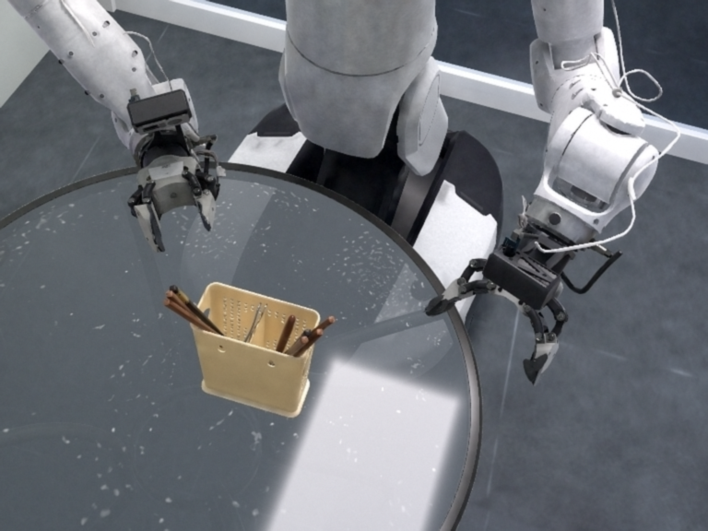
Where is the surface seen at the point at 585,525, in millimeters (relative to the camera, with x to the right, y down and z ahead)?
(484, 544, 1871)

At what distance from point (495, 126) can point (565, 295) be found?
60.8cm

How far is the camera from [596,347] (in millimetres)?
2149

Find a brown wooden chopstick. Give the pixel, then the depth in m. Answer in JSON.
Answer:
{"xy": [183, 314], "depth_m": 0.999}

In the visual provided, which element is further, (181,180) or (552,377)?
(552,377)

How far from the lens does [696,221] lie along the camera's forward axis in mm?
2422

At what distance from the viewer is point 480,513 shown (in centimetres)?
187.1

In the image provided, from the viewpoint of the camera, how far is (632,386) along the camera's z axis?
6.850 ft

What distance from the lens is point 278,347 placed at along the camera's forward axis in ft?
3.636

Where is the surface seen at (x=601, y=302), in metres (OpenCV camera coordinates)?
(0.617, 0.093, 2.231)

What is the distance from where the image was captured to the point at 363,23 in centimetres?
121.3

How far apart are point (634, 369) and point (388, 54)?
1179 mm

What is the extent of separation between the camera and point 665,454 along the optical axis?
78.16 inches

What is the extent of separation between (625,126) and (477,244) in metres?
0.944

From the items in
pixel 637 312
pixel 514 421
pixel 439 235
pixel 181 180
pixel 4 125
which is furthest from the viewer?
pixel 4 125

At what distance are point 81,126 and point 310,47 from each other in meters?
1.379

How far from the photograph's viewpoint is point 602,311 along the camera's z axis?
2.216 m

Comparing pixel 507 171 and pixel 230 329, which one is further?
pixel 507 171
